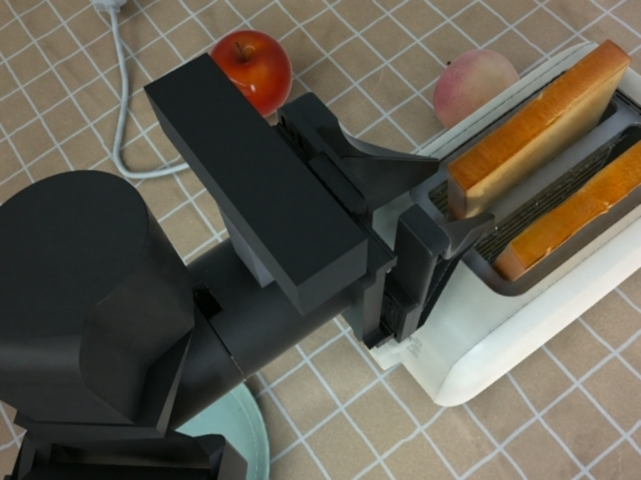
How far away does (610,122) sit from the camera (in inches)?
14.41

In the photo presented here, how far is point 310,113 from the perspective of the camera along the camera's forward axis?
254 millimetres

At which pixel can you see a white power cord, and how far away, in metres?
[115,4], 0.644 metres

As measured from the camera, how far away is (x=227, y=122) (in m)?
0.19

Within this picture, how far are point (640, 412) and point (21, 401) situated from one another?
0.43m

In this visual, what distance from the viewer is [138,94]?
0.63 m

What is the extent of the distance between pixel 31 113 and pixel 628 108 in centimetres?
56.5

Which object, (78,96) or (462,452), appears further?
(78,96)

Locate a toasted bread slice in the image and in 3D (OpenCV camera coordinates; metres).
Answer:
(529, 242), at (0.103, 0.001, 0.299)

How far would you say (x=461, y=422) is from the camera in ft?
1.52

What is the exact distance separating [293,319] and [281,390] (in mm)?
258

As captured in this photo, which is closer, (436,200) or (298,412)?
(436,200)

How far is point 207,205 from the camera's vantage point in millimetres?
567

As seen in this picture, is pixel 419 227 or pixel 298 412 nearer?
pixel 419 227

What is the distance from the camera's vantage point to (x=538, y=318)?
330mm

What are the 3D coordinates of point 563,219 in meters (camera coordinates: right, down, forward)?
(0.120, -0.010, 0.300)

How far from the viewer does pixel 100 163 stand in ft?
1.98

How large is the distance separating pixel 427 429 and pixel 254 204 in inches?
13.47

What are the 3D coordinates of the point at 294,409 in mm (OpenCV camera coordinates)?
(-21, 136, 486)
